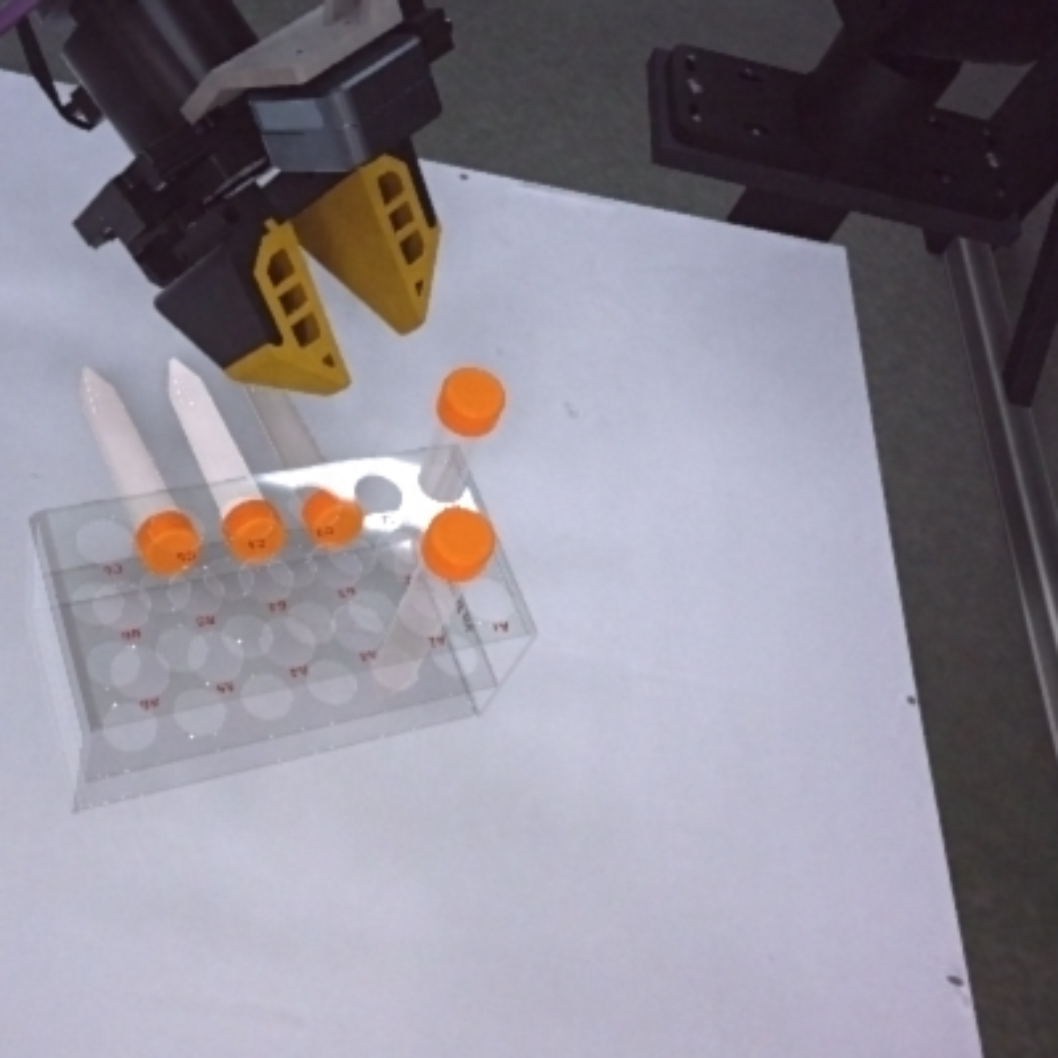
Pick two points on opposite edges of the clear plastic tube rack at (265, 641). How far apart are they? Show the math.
Physical span ≈ 16.1 cm
Edges: (37, 666), (505, 553)
Apparent span = √((505 − 37)² + (666 − 553)²) = 481 px
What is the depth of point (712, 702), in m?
0.548
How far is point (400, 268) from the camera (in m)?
0.475
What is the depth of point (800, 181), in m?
0.726
